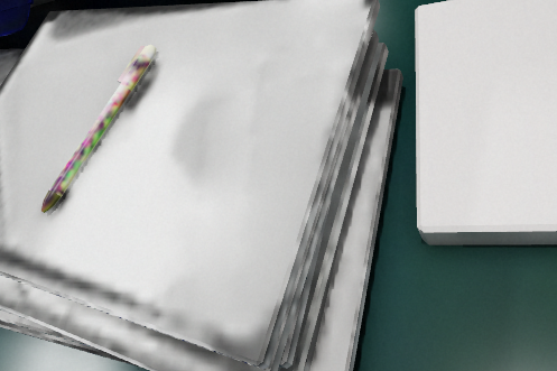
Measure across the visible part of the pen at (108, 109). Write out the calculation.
True span ~ 8.8 cm
Edges: (41, 210), (152, 44)
Span in pixels = sqrt((152 - 41)**2 + (210 - 44)**2) = 200 px
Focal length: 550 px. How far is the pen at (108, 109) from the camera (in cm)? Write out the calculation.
Distance from the camera = focal length * true span / span in pixels = 550 * 8.8 / 200 = 24.2 cm
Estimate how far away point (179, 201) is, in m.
0.21
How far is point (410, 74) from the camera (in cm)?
26.8
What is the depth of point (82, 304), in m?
0.20
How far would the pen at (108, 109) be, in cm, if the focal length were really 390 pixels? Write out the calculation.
Distance from the camera = focal length * true span / span in pixels = 390 * 8.8 / 200 = 17.2 cm
